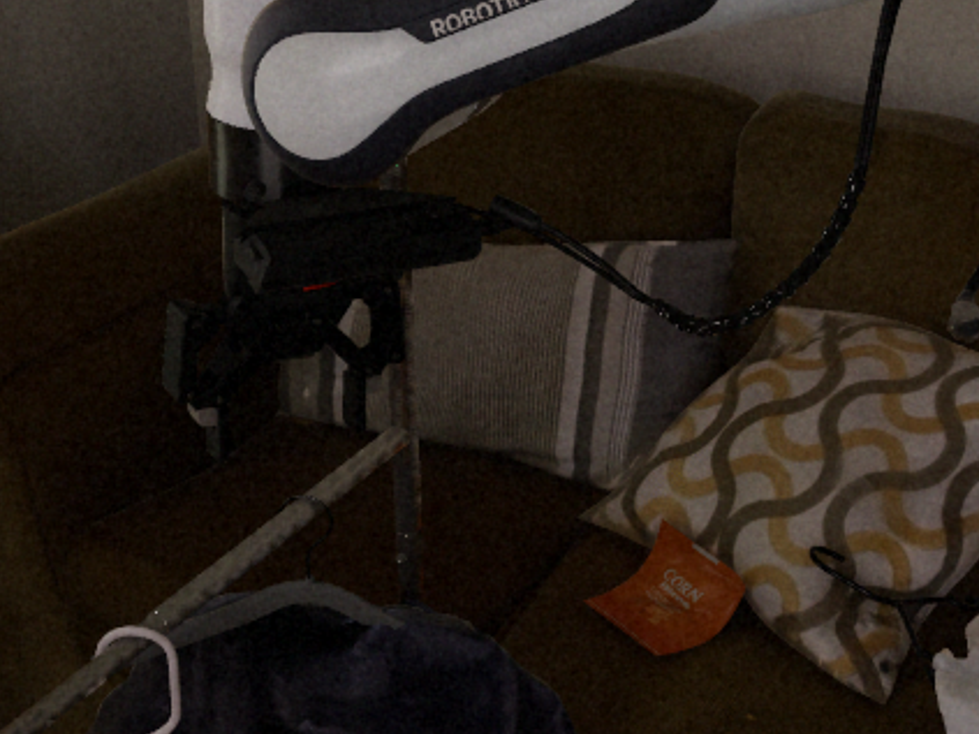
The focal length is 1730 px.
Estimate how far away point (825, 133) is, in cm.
218.1
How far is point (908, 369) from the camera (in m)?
1.934
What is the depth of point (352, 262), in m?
0.951
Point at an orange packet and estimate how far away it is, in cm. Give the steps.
Pixel: (695, 607)
Opposite edges: (634, 639), (703, 548)
Apparent size = sqrt((703 - 634)^2 + (639 - 548)^2) = 114 px
Physical size: about 12.7 cm
Distance = focal length * physical size / apparent size = 1730 * 12.7 / 114 = 192.7 cm
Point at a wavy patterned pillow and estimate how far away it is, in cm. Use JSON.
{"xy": [957, 431], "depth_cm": 186.8}
